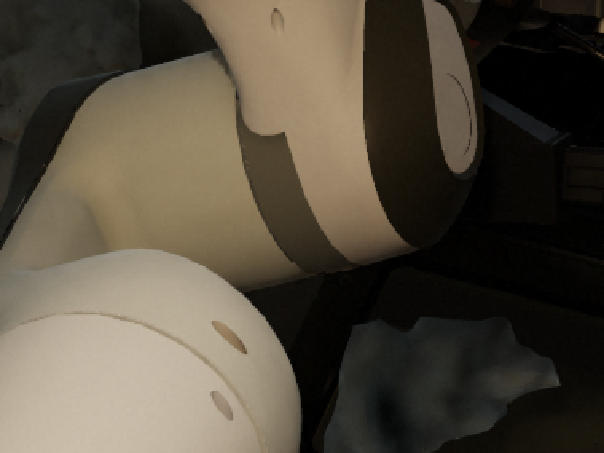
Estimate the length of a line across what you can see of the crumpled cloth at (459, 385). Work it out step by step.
Actual size: about 11.4 cm
Edges: (337, 385), (560, 385)
Size in the image = 560 - 337 = 223 px
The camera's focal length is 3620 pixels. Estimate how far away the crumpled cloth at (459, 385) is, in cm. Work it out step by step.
Distance = focal length * actual size / size in the image = 3620 * 11.4 / 223 = 185.1 cm
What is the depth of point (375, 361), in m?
1.828
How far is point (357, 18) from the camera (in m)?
1.368
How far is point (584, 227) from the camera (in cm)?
191.8
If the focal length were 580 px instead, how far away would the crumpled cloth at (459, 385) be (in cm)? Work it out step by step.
Distance = focal length * actual size / size in the image = 580 * 11.4 / 223 = 29.7 cm
